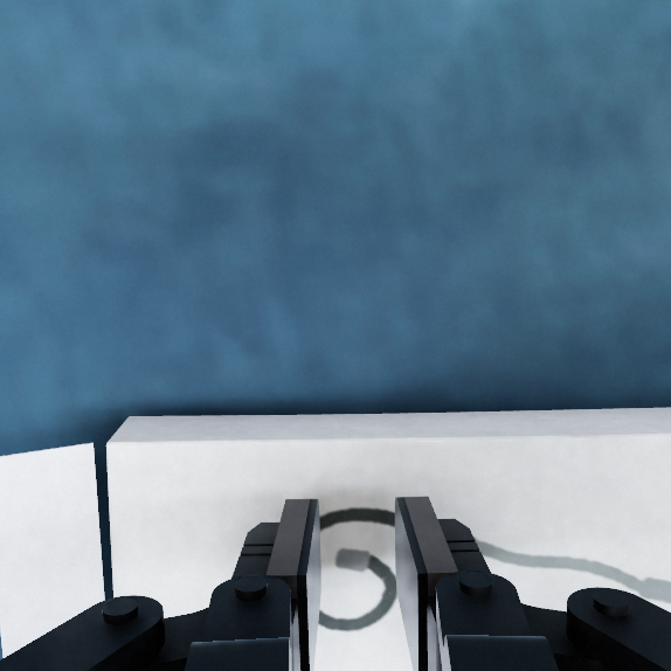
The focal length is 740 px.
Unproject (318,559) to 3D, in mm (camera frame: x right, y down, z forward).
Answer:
(-3, 46, 151)

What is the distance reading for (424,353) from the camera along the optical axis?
0.598 ft

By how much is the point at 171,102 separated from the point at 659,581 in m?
0.157

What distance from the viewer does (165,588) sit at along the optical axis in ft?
0.545

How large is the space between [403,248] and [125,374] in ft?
0.247

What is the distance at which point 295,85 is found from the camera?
17.3cm

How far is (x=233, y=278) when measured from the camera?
0.588 feet

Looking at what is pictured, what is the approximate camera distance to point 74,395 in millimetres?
183

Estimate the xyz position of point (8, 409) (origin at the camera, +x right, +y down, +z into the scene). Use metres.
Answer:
(-0.082, 0.019, 0.184)

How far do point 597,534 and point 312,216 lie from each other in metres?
0.098

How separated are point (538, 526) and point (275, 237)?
9.0 centimetres

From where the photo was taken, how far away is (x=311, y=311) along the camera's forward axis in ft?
0.592

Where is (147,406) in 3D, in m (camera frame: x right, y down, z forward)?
(-0.047, 0.018, 0.184)

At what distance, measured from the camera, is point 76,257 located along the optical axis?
0.585ft

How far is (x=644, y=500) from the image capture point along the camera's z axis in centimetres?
16.4

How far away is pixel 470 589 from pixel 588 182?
108mm

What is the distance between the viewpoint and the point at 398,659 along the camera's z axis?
6.66 inches

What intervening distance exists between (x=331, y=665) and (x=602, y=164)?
0.437ft
